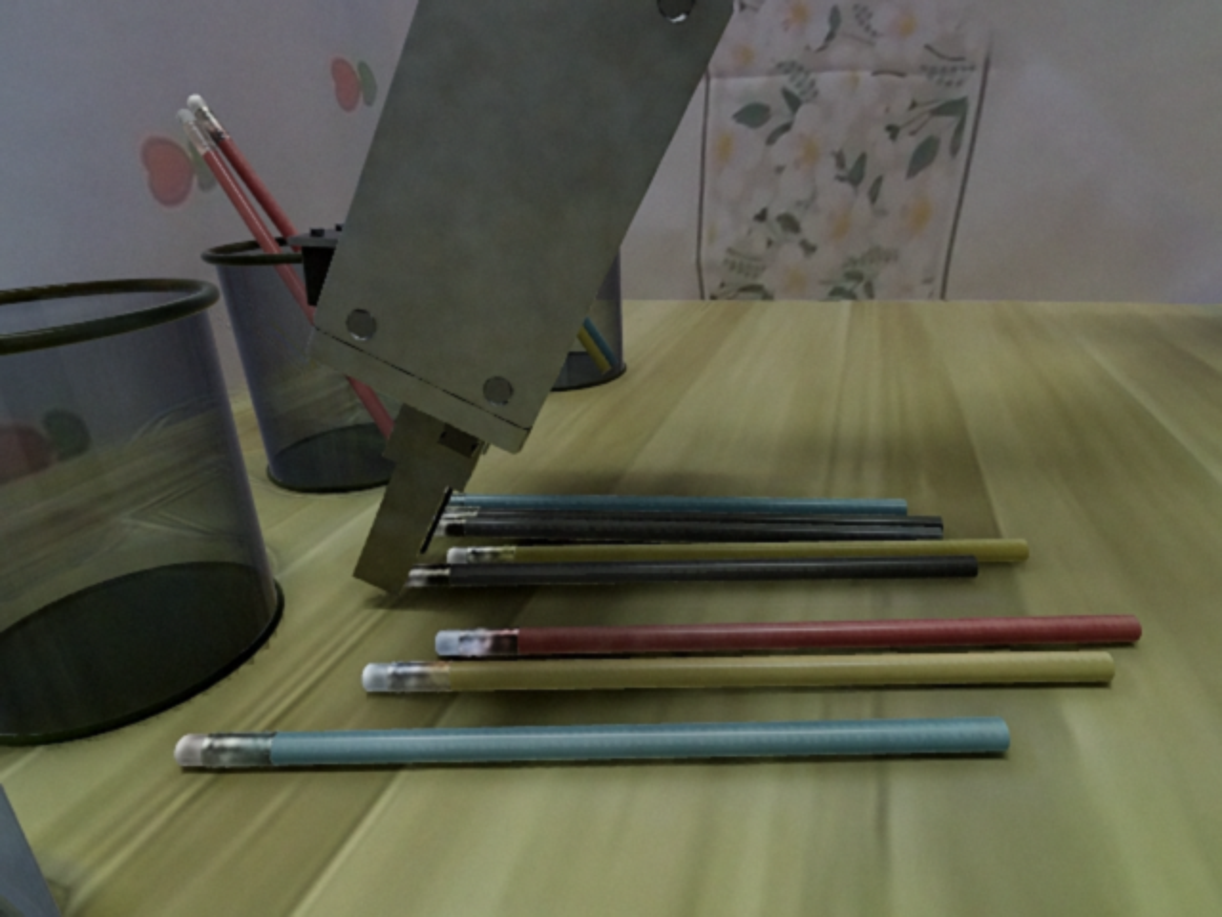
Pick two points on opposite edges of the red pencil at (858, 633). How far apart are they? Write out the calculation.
Actual span ≈ 18.6 cm
Endpoints: (435, 643), (1141, 627)
Apparent span = √((1141 − 435)² + (643 − 627)²) = 706 px
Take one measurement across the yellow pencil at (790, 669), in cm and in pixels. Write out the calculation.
Actual span ≈ 18.5 cm
Endpoints: (363, 676), (1114, 665)
Apparent span = √((1114 − 363)² + (676 − 665)²) = 751 px
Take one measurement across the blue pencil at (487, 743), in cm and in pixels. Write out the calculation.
Actual span ≈ 18.4 cm
Endpoints: (176, 750), (1007, 733)
Apparent span = √((1007 − 176)² + (750 − 733)²) = 831 px
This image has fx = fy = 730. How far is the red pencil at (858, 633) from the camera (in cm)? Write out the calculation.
Distance = focal length × actual span / apparent span = 730 × 18.6 / 706 = 19.2 cm
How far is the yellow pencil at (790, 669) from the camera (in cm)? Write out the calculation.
Distance = focal length × actual span / apparent span = 730 × 18.5 / 751 = 18.0 cm
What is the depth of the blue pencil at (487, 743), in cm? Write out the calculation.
Distance = focal length × actual span / apparent span = 730 × 18.4 / 831 = 16.2 cm
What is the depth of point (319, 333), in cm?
13.1
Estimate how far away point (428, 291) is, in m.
0.127
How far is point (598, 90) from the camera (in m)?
0.113
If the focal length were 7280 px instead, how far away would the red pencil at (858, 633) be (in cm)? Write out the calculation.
Distance = focal length × actual span / apparent span = 7280 × 18.6 / 706 = 191.8 cm
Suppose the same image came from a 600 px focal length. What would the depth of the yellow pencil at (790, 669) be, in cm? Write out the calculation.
Distance = focal length × actual span / apparent span = 600 × 18.5 / 751 = 14.8 cm
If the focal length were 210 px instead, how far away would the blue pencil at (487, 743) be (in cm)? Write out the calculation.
Distance = focal length × actual span / apparent span = 210 × 18.4 / 831 = 4.6 cm
